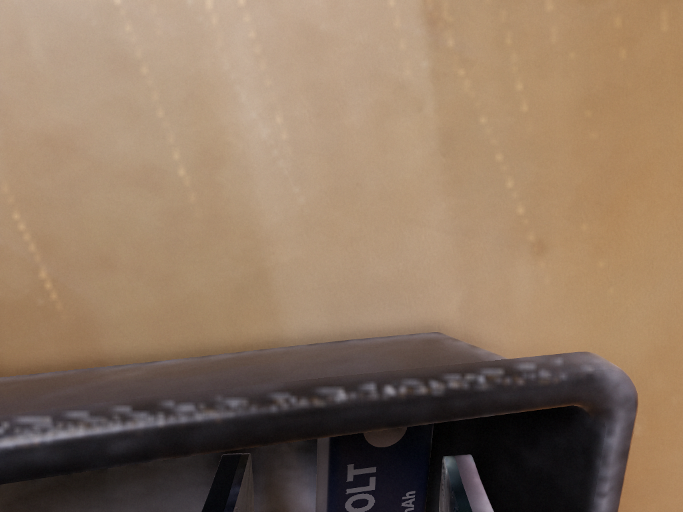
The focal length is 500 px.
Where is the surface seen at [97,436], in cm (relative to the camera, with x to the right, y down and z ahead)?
(-3.4, 2.5, 6.9)

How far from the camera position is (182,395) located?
0.250 ft

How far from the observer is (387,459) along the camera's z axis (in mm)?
119

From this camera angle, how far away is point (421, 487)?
0.405 feet

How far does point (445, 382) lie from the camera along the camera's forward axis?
0.270 ft

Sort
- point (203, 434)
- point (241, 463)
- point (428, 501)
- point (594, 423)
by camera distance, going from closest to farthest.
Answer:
point (203, 434) < point (594, 423) < point (241, 463) < point (428, 501)

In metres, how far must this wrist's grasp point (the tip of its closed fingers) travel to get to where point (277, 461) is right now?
0.020

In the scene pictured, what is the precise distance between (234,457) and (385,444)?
0.035m

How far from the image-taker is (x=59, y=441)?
68mm

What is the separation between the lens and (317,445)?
0.439 feet

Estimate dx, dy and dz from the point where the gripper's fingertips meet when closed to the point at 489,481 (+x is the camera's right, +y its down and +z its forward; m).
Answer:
(0.036, 0.001, 0.000)

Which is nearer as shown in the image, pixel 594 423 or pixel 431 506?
pixel 594 423

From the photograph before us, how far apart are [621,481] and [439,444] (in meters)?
0.054

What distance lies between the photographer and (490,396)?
0.083 m

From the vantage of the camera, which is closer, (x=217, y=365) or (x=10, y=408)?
(x=10, y=408)

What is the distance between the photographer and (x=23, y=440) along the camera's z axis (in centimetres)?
6.7

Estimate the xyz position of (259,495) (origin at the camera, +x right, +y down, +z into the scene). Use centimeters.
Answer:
(-2.2, 6.4, 13.3)

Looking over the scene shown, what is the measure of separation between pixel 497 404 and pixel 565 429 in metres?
0.027

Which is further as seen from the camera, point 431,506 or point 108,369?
point 431,506

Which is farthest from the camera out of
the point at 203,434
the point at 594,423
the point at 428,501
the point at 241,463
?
the point at 428,501

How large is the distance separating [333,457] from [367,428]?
4.2 cm

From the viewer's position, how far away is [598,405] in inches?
3.54

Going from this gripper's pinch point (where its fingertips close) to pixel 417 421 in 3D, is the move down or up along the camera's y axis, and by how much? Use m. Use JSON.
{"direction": "up", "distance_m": 0.029}

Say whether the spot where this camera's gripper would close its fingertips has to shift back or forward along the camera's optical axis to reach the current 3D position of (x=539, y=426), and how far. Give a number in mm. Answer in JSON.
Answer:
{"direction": "back", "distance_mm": 17}

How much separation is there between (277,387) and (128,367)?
5.1cm

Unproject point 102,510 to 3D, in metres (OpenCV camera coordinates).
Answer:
(-0.060, 0.063, 0.124)

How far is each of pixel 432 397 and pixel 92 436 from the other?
5.1 cm
